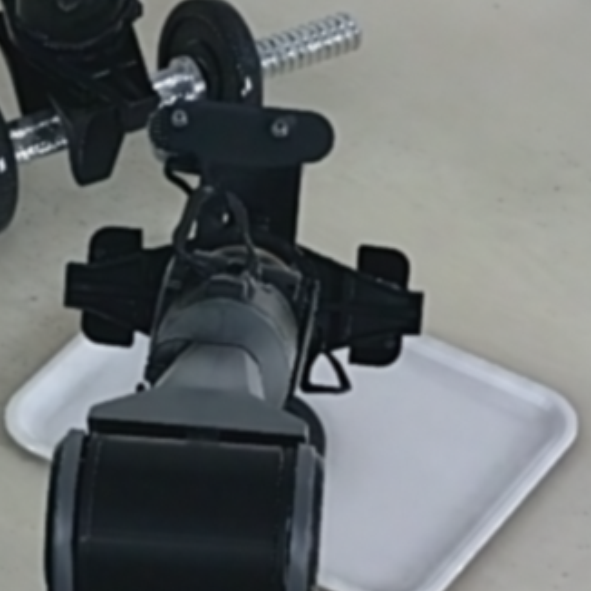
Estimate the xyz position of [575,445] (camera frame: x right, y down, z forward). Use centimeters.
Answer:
(15.0, 8.0, 202.2)

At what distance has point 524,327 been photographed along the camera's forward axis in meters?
2.095

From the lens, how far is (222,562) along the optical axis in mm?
1334

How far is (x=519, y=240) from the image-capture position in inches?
84.81

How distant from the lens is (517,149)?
7.281 ft

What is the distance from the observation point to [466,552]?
1.934 meters

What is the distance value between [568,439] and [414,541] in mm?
110

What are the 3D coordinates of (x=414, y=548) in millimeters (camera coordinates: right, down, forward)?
(61, 130, 1948)

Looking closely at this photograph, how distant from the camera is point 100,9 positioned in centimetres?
205.2

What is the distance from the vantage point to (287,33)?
2196 mm

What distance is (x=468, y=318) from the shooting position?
209.9 centimetres

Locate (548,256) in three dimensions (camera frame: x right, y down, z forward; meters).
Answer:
(0.143, -0.022, 2.144)

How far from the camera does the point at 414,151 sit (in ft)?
7.262

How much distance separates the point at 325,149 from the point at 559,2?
0.661 meters
